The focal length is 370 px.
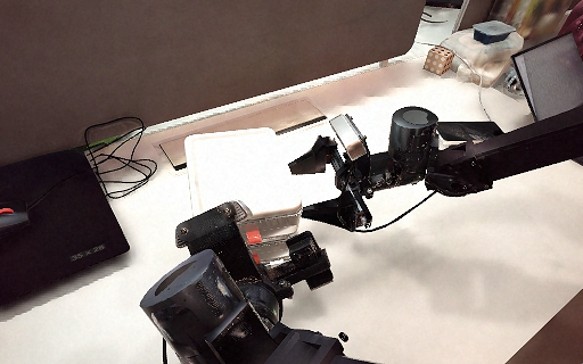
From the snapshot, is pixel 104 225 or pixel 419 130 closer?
pixel 419 130

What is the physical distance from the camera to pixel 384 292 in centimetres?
56.1

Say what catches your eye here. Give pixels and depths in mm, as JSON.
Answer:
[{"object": "patterned cube", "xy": [435, 58], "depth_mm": 1063}, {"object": "lunch box", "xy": [482, 36], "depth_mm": 1069}, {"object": "mouse mat", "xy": [83, 216], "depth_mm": 597}]

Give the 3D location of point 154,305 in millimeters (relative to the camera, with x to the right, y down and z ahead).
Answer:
(-87, 79, 237)

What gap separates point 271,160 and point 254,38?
1.277 feet

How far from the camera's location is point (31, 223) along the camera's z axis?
0.58m

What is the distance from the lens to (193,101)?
80.0 centimetres

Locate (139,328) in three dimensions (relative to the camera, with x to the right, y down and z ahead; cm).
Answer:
(-20.3, 19.5, 49.6)

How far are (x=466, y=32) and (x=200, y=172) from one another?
3.359 feet

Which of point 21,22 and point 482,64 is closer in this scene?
point 21,22

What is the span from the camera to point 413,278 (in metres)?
0.58

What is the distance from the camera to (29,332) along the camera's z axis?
48.2 centimetres

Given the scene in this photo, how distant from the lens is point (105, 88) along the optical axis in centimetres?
67.8

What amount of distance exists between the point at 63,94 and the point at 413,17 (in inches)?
35.08

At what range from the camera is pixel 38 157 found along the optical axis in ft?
2.24

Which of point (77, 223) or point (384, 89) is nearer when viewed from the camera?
point (77, 223)

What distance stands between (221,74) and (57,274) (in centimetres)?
49.0

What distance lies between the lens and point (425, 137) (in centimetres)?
50.5
